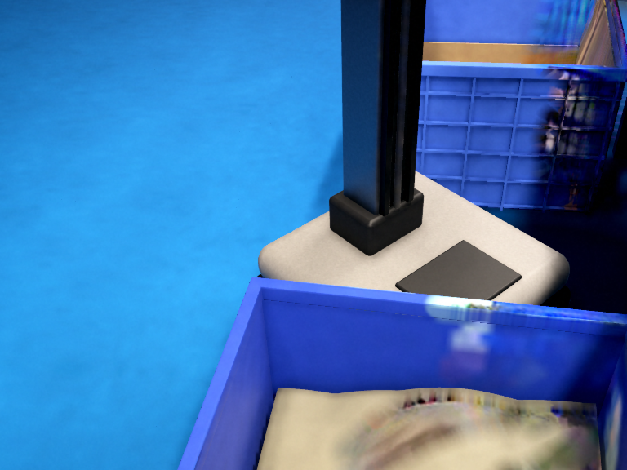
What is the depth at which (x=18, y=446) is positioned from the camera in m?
1.376

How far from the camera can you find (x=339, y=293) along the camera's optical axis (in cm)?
107.7

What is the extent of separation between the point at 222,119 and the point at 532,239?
1.168 m

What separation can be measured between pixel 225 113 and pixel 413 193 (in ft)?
3.456

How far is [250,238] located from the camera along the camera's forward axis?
1830 mm

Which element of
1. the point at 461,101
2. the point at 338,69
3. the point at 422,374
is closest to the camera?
the point at 422,374

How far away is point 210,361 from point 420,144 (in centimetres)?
74.5

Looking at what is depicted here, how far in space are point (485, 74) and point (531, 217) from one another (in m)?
0.422

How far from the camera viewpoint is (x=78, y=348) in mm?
1563

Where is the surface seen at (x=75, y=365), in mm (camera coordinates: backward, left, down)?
(-1528, 506, 277)

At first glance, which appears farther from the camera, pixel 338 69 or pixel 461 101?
pixel 338 69

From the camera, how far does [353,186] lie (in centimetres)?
143.5

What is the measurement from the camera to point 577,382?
3.619ft

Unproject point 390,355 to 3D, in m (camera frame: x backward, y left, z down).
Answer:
(-1.143, -0.123, 0.192)

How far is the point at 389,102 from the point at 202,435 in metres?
0.661

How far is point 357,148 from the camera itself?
1.367 m

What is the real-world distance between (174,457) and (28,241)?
2.643 feet

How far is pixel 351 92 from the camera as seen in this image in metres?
1.306

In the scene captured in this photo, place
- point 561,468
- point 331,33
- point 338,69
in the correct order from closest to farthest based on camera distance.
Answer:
1. point 561,468
2. point 338,69
3. point 331,33

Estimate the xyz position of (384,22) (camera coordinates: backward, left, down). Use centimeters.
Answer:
(-117.0, -11.6, -34.6)

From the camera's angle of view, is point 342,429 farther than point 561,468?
Yes

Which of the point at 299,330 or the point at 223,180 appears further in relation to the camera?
the point at 223,180

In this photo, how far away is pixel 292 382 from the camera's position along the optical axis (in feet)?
4.048
